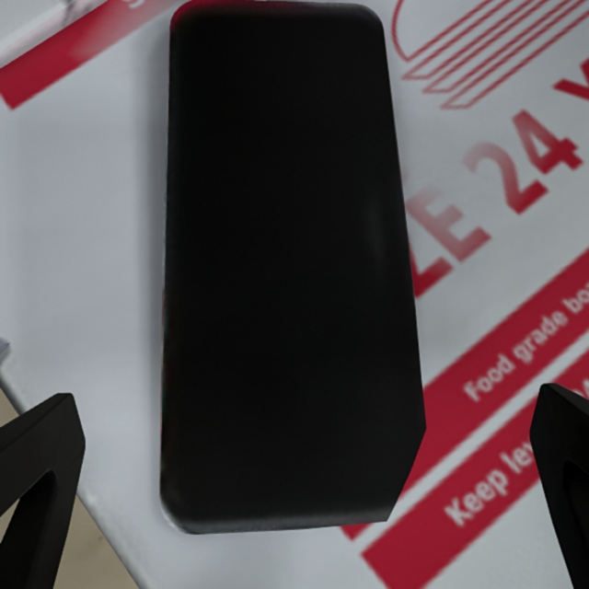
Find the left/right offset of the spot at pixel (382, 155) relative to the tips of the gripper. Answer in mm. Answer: Looks like 27 millimeters to the right.
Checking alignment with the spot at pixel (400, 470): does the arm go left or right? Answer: From what I can see, right.
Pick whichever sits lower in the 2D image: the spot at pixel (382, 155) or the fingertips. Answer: In the 2D image, the fingertips appear lower than the spot at pixel (382, 155).
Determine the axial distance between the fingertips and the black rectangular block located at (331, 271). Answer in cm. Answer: 7.5 centimeters or so.
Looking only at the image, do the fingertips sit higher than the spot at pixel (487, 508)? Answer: Yes.
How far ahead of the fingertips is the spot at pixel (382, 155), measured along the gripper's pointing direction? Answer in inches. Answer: Close to 4.1 inches.
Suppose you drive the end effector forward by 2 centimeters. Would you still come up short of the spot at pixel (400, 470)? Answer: yes
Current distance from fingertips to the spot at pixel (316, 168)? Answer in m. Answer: 0.100 meters away.
